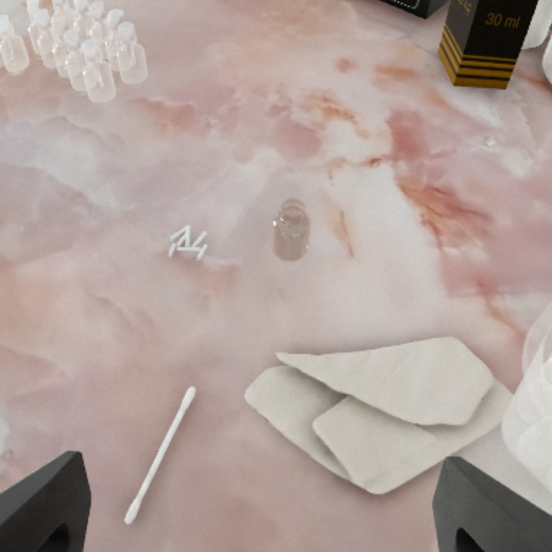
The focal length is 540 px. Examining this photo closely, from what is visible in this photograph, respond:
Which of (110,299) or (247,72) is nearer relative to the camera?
(110,299)

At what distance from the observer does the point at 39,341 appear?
0.27 meters

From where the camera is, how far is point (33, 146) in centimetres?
34.5

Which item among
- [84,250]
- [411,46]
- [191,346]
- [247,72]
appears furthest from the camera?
[411,46]

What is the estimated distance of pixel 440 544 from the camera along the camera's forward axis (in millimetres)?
98

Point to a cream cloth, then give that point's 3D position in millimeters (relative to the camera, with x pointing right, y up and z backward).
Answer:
(337, 419), at (28, -66, -243)

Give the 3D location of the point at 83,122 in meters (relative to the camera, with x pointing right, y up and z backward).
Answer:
(-0.136, 0.109, -0.359)

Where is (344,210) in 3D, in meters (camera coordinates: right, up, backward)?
(0.041, 0.039, -0.321)

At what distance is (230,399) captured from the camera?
0.26m

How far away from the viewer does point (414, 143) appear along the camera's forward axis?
1.165 ft

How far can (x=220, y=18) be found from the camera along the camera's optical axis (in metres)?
0.43

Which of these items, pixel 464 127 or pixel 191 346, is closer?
pixel 191 346

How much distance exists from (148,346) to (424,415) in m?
0.14

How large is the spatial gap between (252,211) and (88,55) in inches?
6.32

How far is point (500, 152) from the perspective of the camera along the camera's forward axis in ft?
1.17

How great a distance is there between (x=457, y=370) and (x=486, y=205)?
123 mm

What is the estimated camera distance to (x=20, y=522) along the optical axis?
0.227ft
